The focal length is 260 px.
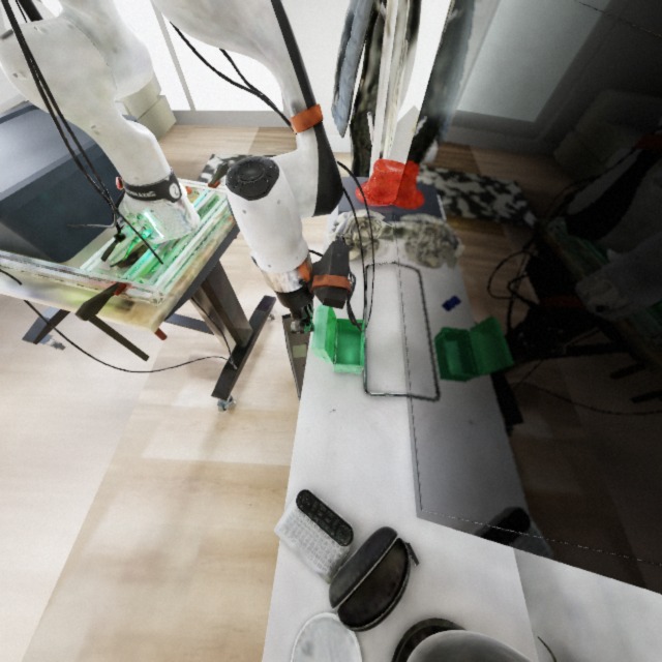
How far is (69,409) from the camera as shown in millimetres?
1219

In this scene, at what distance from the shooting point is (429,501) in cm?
43.8

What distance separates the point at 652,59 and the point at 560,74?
97 millimetres

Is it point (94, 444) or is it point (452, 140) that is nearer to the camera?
point (452, 140)

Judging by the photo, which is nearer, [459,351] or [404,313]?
[459,351]

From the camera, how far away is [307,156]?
37.3 centimetres

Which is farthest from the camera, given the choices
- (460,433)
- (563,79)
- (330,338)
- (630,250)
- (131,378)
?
(131,378)

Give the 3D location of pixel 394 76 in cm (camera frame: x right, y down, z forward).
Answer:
(25.2, -100.8, 101.0)

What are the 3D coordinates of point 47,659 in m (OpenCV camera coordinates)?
(-0.895, 1.036, 0.805)

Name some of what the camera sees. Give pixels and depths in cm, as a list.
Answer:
- green container (333,337): 66.1 cm

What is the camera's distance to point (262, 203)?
1.004 ft

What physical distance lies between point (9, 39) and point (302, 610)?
3.351 ft

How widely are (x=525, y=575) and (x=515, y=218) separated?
767mm

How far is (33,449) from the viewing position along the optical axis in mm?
1125

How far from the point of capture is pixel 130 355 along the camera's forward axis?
1372 millimetres

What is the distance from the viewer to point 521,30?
0.304 m

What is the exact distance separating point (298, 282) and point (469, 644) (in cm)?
50.8

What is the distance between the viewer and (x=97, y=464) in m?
1.094
